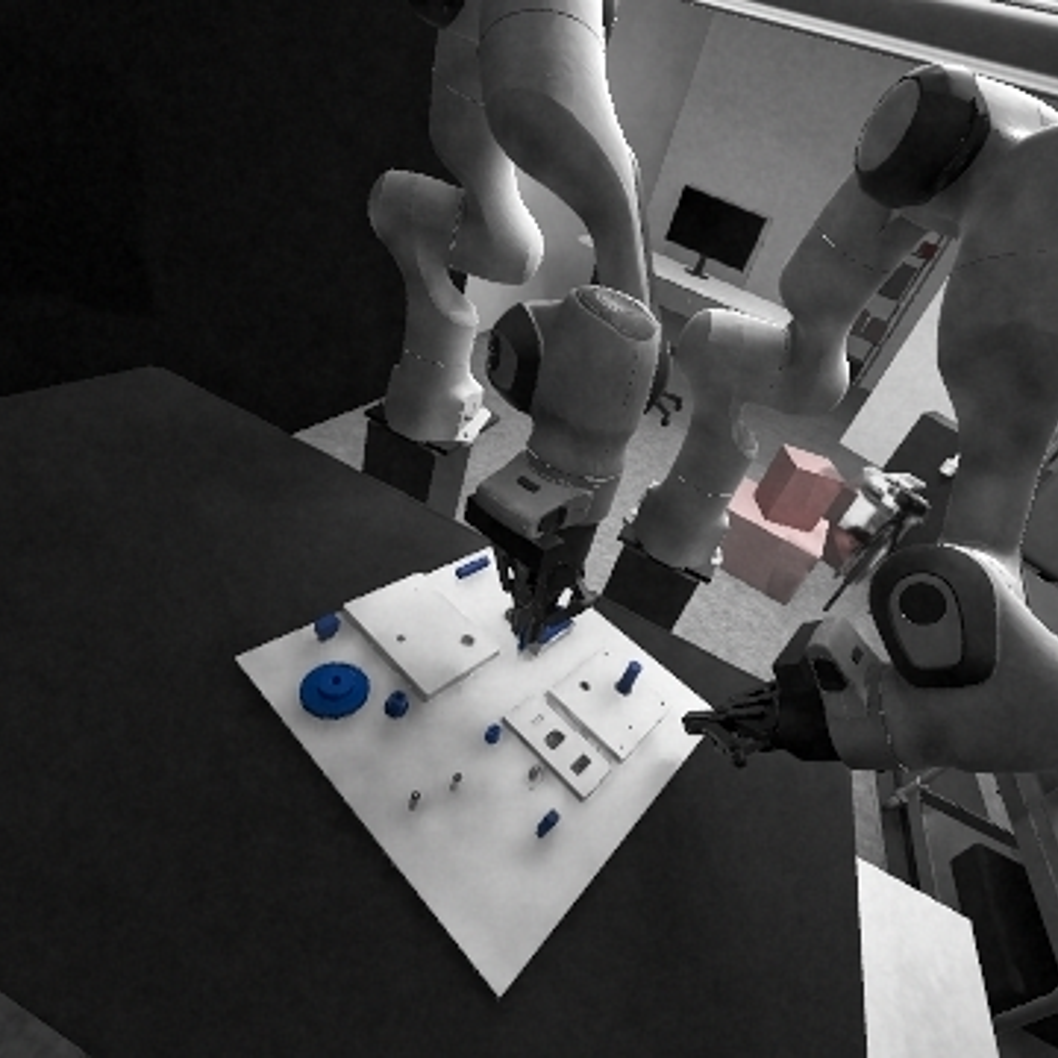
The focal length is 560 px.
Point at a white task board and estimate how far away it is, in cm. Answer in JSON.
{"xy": [471, 674], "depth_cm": 62.4}
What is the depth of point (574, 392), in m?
0.42
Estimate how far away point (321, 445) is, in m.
2.19
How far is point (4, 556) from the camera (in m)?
0.56
